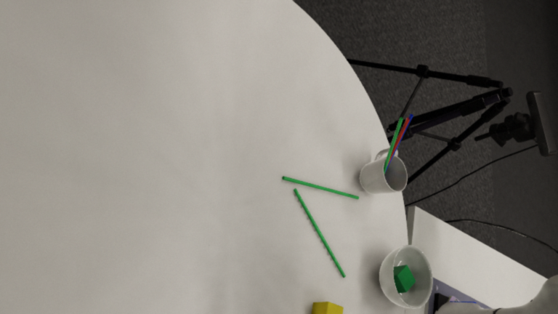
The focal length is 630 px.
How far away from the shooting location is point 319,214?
1493mm

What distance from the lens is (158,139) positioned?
4.097 feet

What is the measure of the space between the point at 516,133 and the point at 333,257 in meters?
0.606

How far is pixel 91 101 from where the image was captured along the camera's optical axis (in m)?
1.172

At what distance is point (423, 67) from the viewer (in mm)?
1985

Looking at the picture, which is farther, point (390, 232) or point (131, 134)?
point (390, 232)

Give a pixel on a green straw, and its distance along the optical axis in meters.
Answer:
(288, 178), 1.441 meters

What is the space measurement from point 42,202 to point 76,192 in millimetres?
63

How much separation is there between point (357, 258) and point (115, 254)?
63.8 cm

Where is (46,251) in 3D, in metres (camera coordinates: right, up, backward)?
(-0.390, -0.159, -1.062)

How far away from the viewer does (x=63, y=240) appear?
1085 millimetres

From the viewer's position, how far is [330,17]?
2.813m

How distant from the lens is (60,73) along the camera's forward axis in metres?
1.143

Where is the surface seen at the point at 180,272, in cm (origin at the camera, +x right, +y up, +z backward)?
(-18.9, -22.3, -122.0)

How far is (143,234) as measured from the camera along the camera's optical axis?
118.5cm

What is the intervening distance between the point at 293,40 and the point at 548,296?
845mm

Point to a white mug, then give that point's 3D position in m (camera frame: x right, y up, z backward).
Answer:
(396, 182), at (0.296, -0.065, -1.598)

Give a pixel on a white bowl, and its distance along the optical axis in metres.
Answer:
(397, 255), 1.607 metres

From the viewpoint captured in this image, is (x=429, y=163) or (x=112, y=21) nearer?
(x=112, y=21)

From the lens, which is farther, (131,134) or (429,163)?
(429,163)
